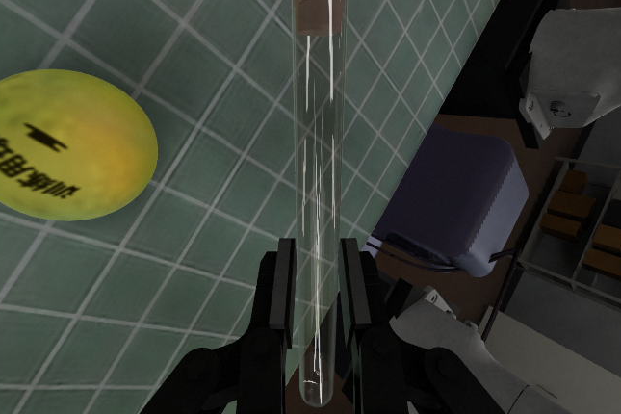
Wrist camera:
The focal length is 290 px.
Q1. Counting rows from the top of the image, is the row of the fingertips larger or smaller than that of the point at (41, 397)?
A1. smaller

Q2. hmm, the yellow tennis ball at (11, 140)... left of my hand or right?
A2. left

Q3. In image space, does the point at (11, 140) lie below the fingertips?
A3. no

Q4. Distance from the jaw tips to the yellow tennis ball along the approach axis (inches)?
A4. 0.5 inches

